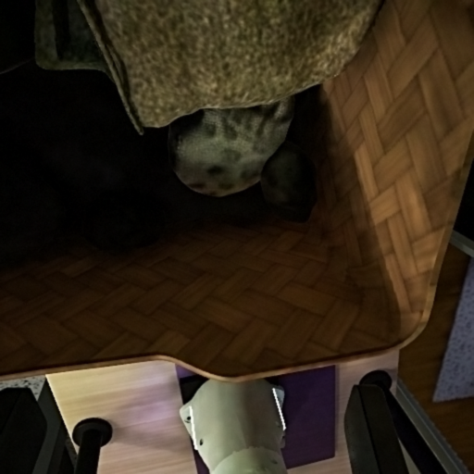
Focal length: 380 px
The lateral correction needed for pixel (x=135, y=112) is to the left.
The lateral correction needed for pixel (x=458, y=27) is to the right.
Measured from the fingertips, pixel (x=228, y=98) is 11.5 cm away.
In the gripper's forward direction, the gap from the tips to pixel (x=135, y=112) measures 9.6 cm.
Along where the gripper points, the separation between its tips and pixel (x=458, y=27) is 7.5 cm.
